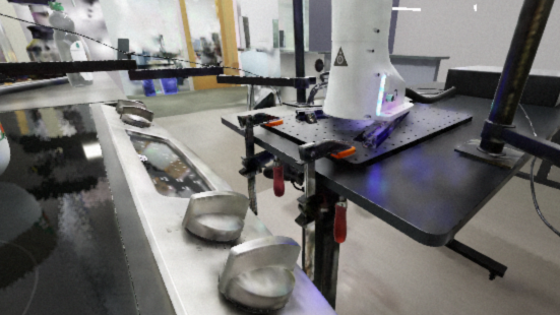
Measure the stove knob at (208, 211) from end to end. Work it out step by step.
Physical size: about 5.2 cm
Edge pixels: (187, 206), (243, 220)
Apparent size = sqrt((243 - 187)^2 + (220 - 206)^2) = 58 px
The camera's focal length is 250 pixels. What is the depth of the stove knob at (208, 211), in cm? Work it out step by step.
Distance = focal length * physical size / apparent size = 250 * 5.2 / 58 = 22.4 cm
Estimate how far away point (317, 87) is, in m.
0.71
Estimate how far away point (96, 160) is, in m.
0.32
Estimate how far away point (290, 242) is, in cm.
18.0
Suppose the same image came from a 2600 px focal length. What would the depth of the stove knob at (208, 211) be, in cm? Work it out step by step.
Distance = focal length * physical size / apparent size = 2600 * 5.2 / 58 = 233.1 cm
